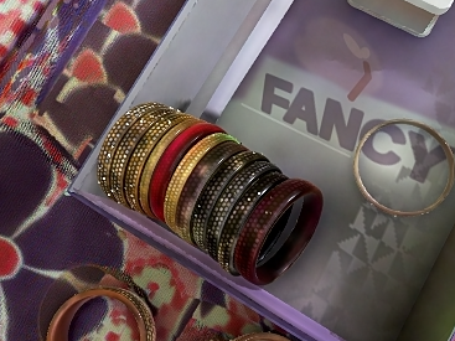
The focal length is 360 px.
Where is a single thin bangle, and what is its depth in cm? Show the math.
Position in the image: (356, 166)
Edges: (368, 132), (439, 203)
Apparent span = √((439 − 368)² + (203 − 132)²) = 100 px
Actual span ≈ 6.6 cm
Depth = focal length × actual span / apparent span = 360 × 6.6 / 100 = 23.8 cm
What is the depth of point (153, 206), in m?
0.198
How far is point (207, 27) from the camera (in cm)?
22.5
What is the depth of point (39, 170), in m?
0.260
